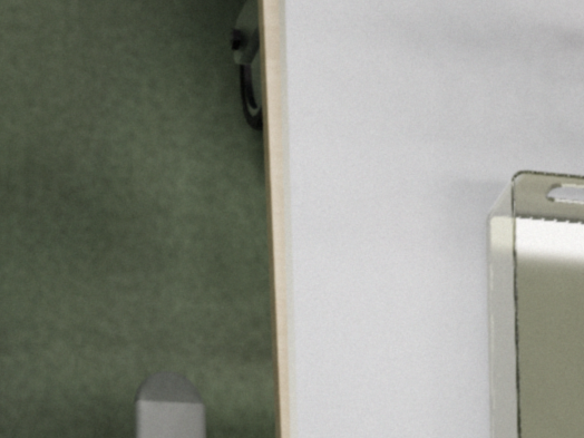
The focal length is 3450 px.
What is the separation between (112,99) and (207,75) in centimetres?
9.7

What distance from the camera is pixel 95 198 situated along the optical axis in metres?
3.13

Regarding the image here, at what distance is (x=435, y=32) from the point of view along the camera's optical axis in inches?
100.93

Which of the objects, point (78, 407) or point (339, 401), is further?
point (78, 407)

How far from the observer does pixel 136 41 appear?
3.21 m

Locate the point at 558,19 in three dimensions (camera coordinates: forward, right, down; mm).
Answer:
(2593, 201, -150)

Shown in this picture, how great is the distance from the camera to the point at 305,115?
2.51 metres

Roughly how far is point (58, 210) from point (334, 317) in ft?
2.33

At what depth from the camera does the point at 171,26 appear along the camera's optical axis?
3.22 metres

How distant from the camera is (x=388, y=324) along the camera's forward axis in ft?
8.08

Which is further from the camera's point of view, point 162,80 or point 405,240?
point 162,80

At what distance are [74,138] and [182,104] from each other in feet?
0.36

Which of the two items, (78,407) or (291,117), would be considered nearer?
(291,117)

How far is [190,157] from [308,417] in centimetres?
78.3

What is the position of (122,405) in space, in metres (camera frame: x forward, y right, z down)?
(3.061, -0.151, 0.165)

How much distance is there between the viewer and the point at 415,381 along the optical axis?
2452mm

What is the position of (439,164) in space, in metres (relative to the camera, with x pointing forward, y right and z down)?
(2.523, 0.108, -0.040)

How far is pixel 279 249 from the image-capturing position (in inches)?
98.05

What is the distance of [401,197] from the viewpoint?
98.62 inches

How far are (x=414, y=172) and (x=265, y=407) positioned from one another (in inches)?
24.57

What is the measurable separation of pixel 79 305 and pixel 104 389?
8.1 centimetres
